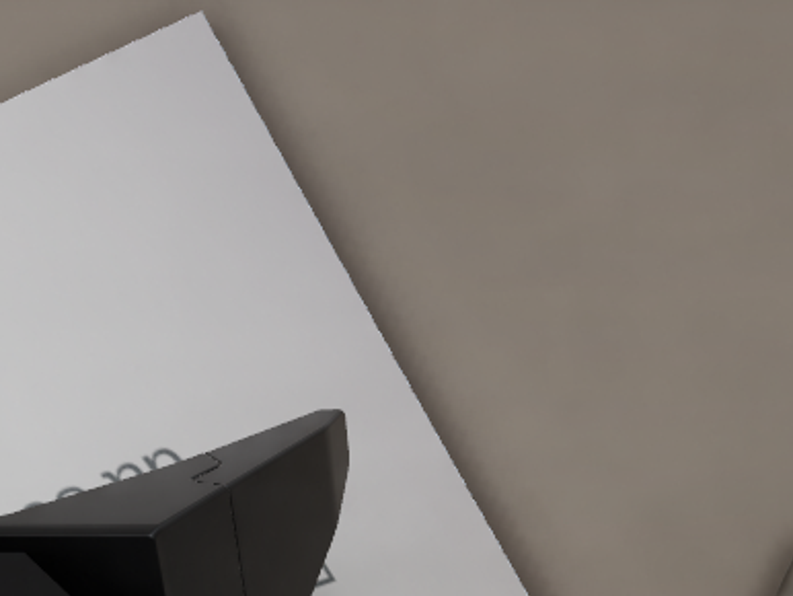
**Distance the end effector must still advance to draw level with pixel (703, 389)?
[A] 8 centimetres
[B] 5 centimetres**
[A]

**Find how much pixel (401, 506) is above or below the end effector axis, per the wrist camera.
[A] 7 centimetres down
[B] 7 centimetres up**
[A]

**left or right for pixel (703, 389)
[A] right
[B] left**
[A]

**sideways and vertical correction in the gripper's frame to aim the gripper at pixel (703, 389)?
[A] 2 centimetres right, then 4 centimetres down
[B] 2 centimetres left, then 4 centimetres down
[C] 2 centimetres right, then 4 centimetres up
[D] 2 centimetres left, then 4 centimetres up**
[A]

